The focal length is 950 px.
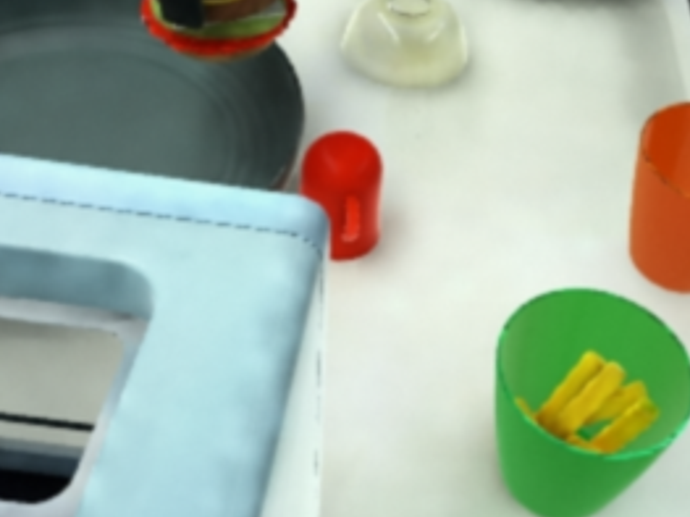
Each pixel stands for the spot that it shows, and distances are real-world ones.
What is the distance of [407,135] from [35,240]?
1.182ft

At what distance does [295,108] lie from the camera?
535mm

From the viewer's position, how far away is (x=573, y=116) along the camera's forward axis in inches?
22.84

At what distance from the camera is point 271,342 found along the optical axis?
20.8 centimetres

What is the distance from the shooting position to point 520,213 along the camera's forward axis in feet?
1.711

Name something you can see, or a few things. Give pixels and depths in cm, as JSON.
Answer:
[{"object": "burger toy", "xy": [253, 19], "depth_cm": 48.6}, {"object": "green cup", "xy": [533, 366], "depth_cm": 40.8}, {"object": "orange cup", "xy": [678, 237], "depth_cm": 44.6}, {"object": "upturned white bowl", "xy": [381, 35], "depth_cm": 57.7}]

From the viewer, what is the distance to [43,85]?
0.561m

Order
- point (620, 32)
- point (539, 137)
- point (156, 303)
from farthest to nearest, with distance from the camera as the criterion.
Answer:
point (620, 32) > point (539, 137) > point (156, 303)

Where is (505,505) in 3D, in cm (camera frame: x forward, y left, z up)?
(40.6, -6.9, -10.5)

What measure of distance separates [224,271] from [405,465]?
223 mm

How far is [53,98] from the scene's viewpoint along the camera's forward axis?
21.83 inches

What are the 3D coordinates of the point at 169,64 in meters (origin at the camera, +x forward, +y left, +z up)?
(0.582, 0.104, 0.118)

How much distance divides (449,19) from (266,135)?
0.142 m

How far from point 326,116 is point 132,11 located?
0.462 feet

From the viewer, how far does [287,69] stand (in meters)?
0.545

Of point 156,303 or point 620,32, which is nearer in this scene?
point 156,303

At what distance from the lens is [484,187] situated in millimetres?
534

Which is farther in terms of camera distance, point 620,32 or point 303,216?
point 620,32
